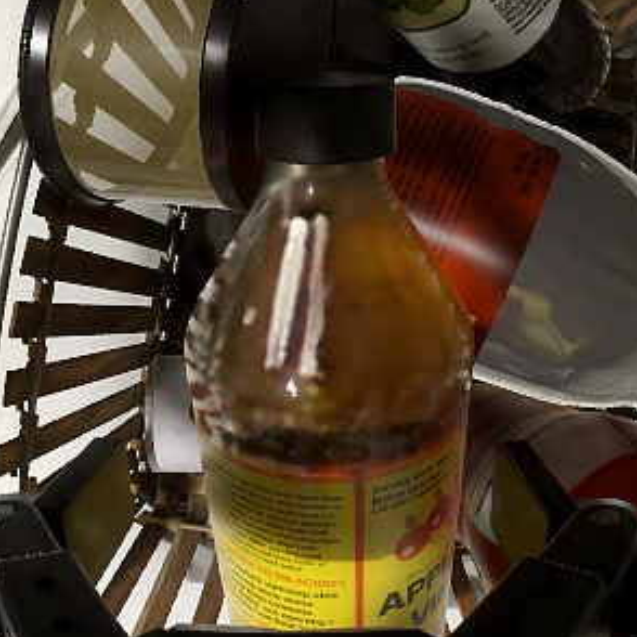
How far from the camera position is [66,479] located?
0.118m

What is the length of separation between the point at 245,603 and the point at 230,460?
0.170 feet

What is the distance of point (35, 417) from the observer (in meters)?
0.172

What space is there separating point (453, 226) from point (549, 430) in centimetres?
7.1

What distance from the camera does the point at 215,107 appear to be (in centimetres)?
12.9

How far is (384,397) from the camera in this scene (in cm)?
13.4

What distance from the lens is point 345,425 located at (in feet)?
0.440

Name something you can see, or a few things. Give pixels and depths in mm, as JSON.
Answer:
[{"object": "clear bottle", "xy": [586, 297], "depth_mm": 172}]

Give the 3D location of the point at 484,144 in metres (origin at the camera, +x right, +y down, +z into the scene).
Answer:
(0.046, -0.048, 0.180)

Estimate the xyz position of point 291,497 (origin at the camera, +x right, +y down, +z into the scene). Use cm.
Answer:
(-0.6, 3.9, 14.4)

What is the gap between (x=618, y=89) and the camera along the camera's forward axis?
10.64 inches

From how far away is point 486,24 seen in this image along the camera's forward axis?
185 mm

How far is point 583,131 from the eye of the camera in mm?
231
